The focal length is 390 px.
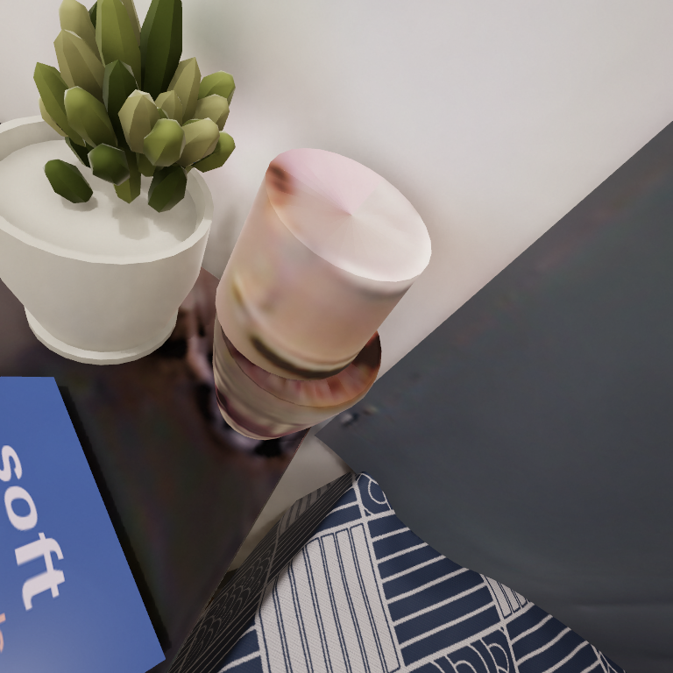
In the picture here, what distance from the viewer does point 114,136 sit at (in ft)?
0.334

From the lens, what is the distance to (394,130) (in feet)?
0.437

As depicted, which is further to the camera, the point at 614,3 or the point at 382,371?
the point at 382,371

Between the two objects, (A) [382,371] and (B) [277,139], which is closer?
(B) [277,139]

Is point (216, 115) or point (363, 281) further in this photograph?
point (216, 115)

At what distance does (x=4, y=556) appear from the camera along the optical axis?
11.2cm

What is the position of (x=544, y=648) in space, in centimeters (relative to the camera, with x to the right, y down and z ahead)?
(13.4, 20.1, 24.8)

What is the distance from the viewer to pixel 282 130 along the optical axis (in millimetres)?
151

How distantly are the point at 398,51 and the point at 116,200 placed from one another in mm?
105

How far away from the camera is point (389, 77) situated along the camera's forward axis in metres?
0.124

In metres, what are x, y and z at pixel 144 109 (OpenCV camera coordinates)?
(-0.045, -0.053, 0.091)

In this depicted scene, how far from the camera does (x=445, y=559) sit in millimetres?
261

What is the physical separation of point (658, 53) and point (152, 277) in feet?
0.498

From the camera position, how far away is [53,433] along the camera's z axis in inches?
5.26

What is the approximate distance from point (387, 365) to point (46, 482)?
0.488ft

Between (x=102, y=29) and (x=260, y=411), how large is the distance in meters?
0.112

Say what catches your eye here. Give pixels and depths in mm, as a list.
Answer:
- brownish-pink cup (267, 396): 124 mm
- pinkish cup (320, 313): 104 mm
- white plant pot (67, 199): 120 mm

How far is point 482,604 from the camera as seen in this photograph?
0.800 ft
